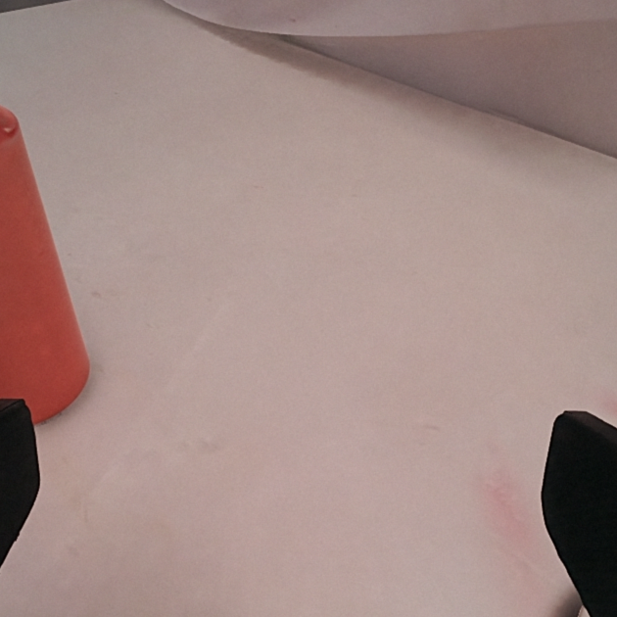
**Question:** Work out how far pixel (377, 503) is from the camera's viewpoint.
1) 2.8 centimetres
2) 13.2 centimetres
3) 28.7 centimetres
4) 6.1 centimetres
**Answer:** 3

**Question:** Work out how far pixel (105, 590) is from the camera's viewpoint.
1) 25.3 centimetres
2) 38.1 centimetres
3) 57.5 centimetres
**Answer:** 1

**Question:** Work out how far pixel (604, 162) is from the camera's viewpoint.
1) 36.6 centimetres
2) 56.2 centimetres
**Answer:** 2

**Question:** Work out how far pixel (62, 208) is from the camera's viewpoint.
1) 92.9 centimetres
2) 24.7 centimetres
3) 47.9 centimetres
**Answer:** 3

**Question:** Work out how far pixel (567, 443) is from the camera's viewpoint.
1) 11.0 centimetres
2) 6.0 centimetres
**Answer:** 1

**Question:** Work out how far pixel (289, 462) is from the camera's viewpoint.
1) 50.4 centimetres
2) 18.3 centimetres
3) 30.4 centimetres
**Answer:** 3

